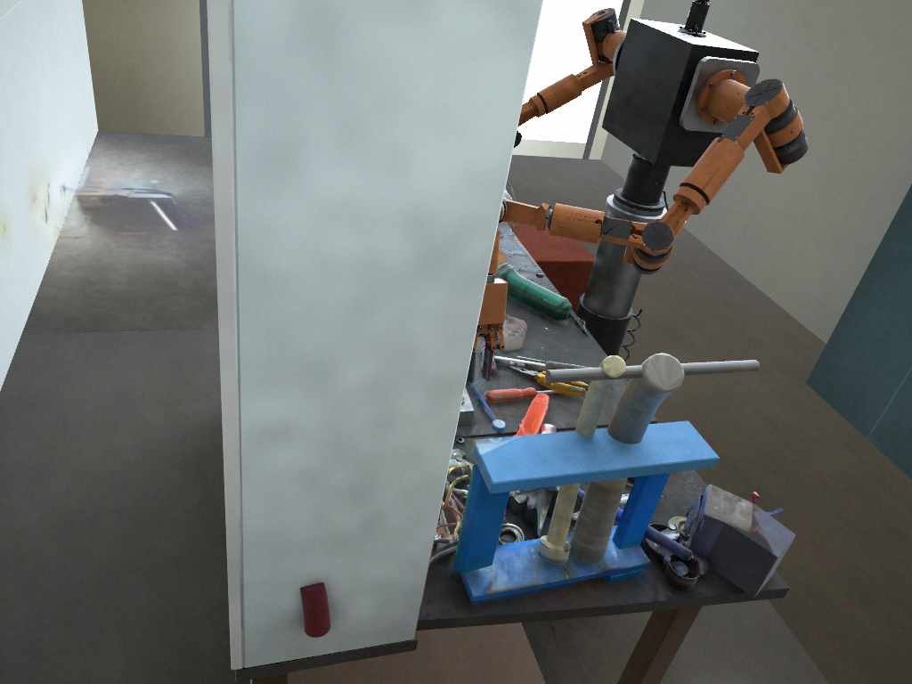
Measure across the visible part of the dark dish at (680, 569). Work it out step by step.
Real span ≈ 5.3 cm
Opposite edges: (664, 569), (699, 576)
Span in pixels = sqrt((699 - 664)^2 + (576 - 569)^2) = 36 px
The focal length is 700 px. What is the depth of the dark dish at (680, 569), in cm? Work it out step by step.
Depth = focal length * real span / span in pixels = 700 * 5.3 / 36 = 103.1 cm
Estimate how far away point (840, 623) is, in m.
2.43
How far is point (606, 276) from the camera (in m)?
1.91
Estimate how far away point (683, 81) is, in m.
1.53
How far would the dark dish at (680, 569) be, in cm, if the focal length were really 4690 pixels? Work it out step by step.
Depth = focal length * real span / span in pixels = 4690 * 5.3 / 36 = 690.5 cm
